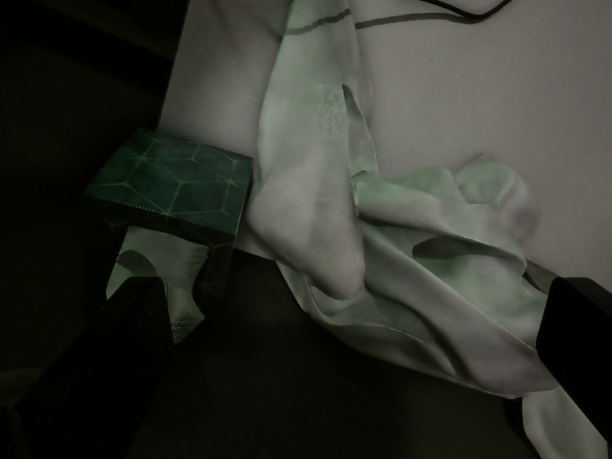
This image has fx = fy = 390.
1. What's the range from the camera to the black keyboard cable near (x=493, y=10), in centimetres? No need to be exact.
32 cm
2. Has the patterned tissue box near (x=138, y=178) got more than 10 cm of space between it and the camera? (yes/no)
yes
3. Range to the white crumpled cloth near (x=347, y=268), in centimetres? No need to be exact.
39 cm
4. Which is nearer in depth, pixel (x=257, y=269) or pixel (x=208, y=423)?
pixel (x=208, y=423)
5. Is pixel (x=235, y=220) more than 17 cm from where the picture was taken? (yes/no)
yes
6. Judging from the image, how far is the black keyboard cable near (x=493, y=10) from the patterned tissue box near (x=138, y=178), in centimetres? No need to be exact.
32 cm
